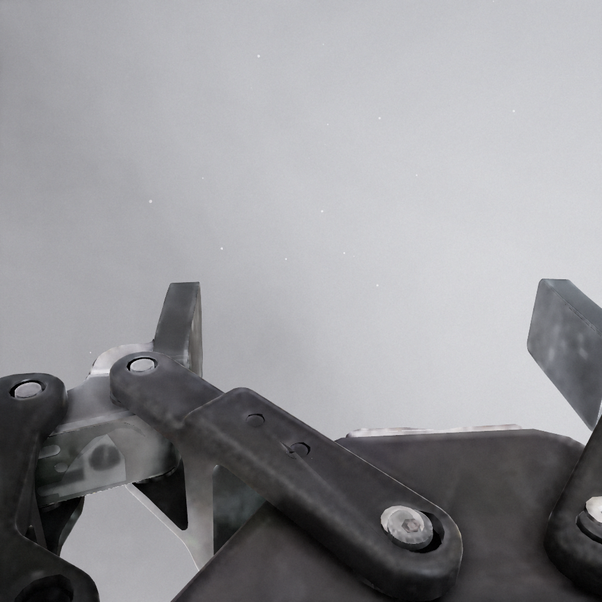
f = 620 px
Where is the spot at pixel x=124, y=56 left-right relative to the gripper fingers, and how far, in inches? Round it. Left 4 in
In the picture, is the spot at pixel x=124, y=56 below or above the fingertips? Above
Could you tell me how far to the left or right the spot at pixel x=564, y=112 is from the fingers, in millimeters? Right 133 mm
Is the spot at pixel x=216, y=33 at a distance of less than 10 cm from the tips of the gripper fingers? No
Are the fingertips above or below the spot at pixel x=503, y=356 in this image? Above
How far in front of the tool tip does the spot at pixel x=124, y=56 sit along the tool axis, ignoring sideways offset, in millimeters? ~195 mm
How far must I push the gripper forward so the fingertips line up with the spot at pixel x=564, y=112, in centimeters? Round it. ~16 cm
